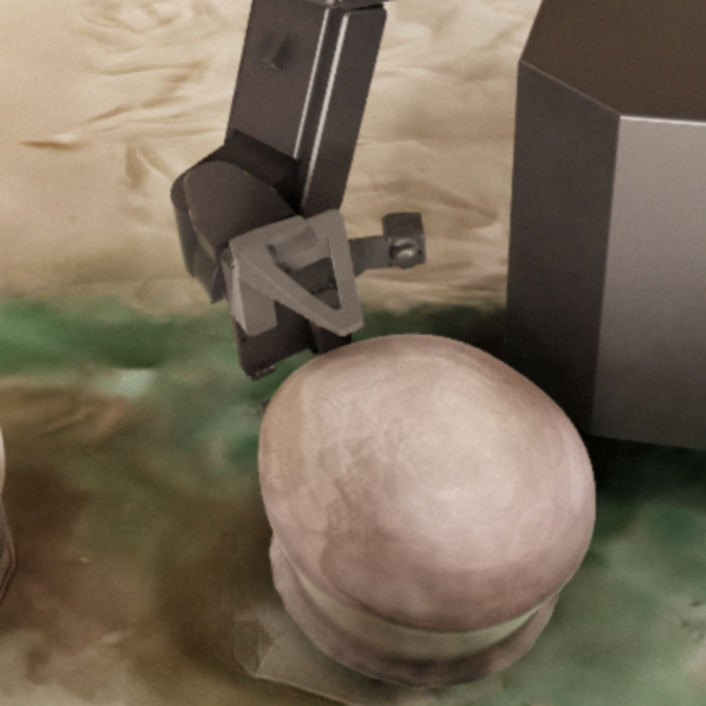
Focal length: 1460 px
- Tell me which of the spot at (x=119, y=278) and the spot at (x=271, y=12) sits nearer to the lens.
= spot at (x=271, y=12)
- Tell me the distance between the spot at (x=166, y=618) and the clay pot near (x=489, y=521). (Unit: m) Just the number.
= 0.214
- In three-dimensional space, how far apart are the spot at (x=614, y=9) and the spot at (x=271, y=12), in m? Just the number.
= 0.210
